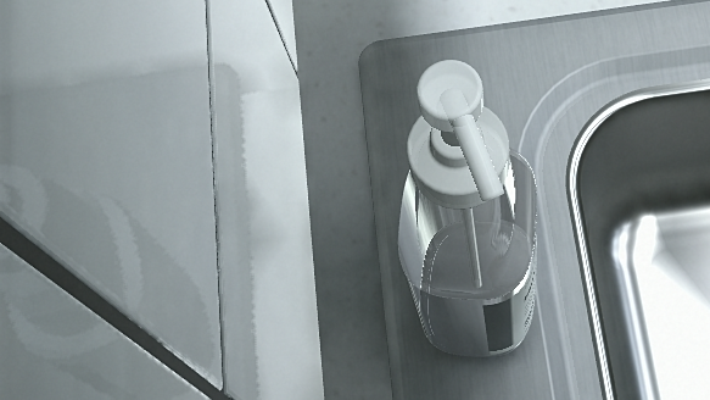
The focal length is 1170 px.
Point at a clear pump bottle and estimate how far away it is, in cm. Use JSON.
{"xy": [467, 178], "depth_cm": 38.4}
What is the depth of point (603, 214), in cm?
68.0
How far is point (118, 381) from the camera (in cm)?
24.6
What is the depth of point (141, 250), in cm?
27.6
